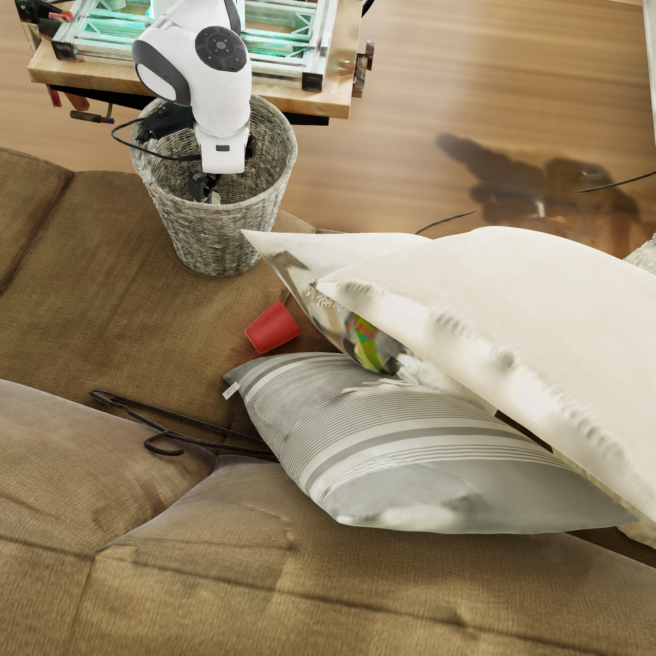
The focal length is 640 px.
Prompt: The clothes hanger at (168, 433) or the grey striped pillow at (401, 457), which one's closer?
Response: the grey striped pillow

Prompt: camera to the spot at (342, 517) distance pls
Give it in centimetres.
Response: 54.4 cm

Prompt: the depth at the cream pillow at (534, 316) (centimetres)?
Response: 64.7 cm

Prompt: The spot at (454, 215) is further than the spot at (325, 37) by how much (centimetres)?
Response: 81.5 cm

Prompt: The spot at (474, 394): less than 110 cm from camera?
Response: yes

